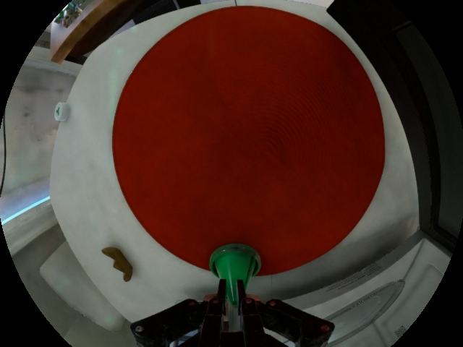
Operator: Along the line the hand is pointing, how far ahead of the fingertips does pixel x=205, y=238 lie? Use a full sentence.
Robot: Only counting the approach direction, pixel x=205, y=238 is forward of the fingertip plane by 4.6 cm.
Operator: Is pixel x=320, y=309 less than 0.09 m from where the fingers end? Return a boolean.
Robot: False
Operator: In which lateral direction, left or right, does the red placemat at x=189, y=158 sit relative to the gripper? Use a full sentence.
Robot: In this image, the red placemat at x=189, y=158 sits on the gripper's left.
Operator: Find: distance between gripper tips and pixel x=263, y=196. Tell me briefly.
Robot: Straight-line range from the fingertips to pixel x=263, y=196: 10.7 cm.
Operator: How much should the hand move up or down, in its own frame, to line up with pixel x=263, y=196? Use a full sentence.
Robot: For the arm to point straight at pixel x=263, y=196, its up/down shift in the end effector's frame is 9.8 cm up.
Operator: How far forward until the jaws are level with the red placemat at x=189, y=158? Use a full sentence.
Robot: The axial distance from the jaws to the red placemat at x=189, y=158 is 1.0 cm.
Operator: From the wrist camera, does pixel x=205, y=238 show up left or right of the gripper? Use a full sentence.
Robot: The lateral correction needed for pixel x=205, y=238 is to the left.
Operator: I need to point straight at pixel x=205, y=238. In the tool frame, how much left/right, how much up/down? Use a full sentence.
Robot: Aligning the claw with pixel x=205, y=238 in gripper coordinates takes 3.3 cm left and 4.3 cm up.
